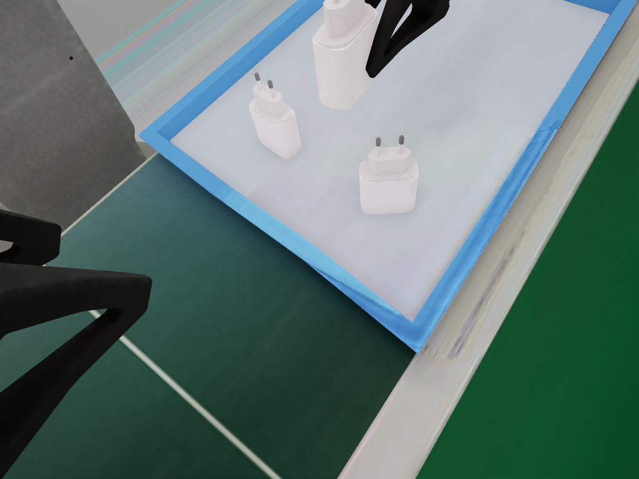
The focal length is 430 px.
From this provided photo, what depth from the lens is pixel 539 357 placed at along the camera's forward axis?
0.320m

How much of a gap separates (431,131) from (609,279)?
0.681 feet

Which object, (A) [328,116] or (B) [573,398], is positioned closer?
(B) [573,398]

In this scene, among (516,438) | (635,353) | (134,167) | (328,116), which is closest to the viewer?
(516,438)

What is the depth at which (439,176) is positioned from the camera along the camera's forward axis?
0.404 metres

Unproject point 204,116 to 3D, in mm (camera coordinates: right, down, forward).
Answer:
(-131, -140, 486)

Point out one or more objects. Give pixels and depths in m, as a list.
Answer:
- white charger (346,82): 0.272 m

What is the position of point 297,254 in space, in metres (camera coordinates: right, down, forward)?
(-0.018, 0.013, 0.359)

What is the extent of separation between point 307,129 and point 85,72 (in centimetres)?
27.1

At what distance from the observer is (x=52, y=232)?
16.7 centimetres

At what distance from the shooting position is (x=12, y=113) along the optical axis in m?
0.448

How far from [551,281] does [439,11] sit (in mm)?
228

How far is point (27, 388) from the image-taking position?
11.8 centimetres

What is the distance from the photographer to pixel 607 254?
358mm

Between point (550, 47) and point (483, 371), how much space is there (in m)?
0.383

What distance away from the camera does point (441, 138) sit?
0.429 metres

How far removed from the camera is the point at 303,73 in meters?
0.507

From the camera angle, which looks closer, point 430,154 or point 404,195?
point 404,195
